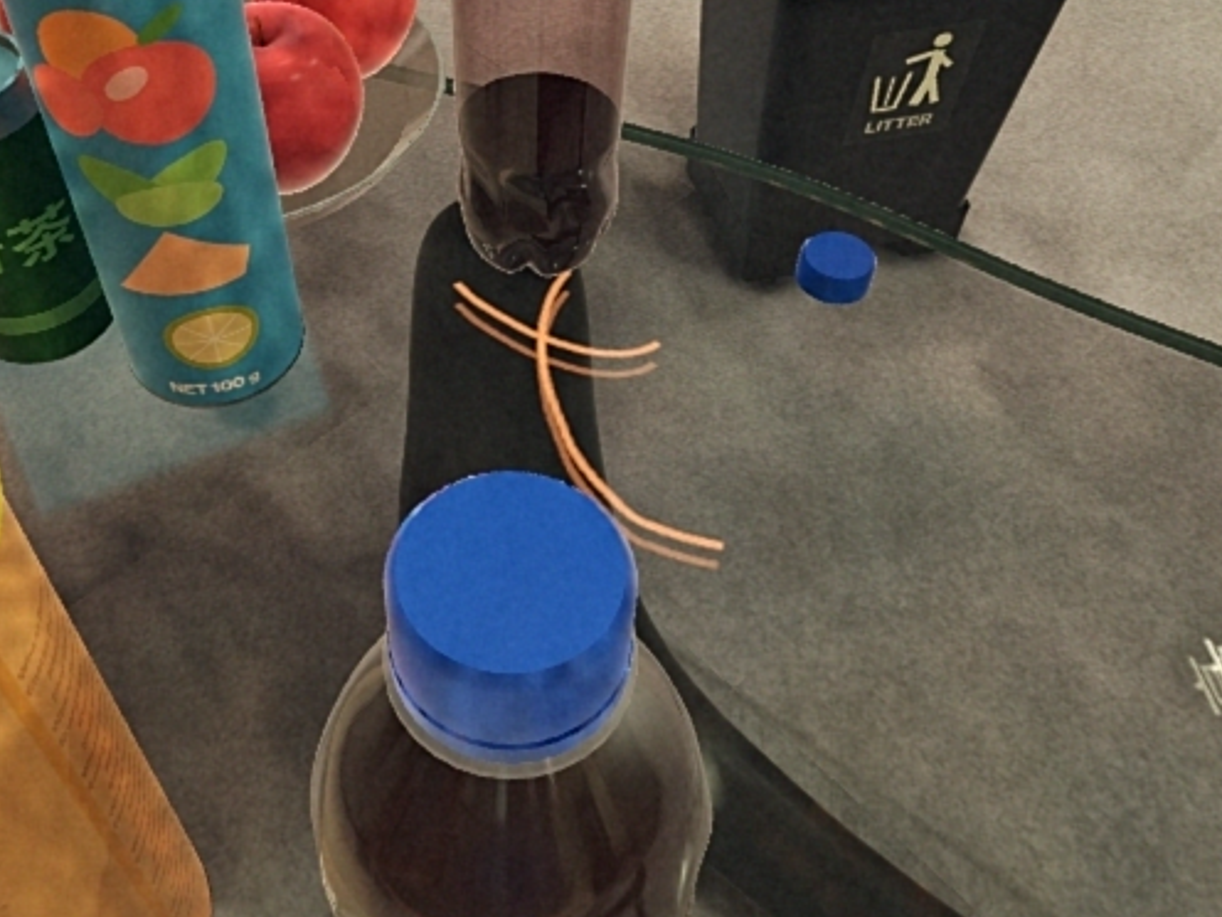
Query: Let me check the distance from the blue bottle cap seen at (841, 277) to the black trash bin seen at (910, 70). Measure in cm. Leave out the unit.
Result: 46.5
Query: Is the breadth of the blue bottle cap seen at (841, 277) smaller than 4.4 centimetres? (yes/no)
Result: yes
Query: Camera distance of the blue canister seen at (166, 124) in cm? Leave out the unit.
Result: 35.2
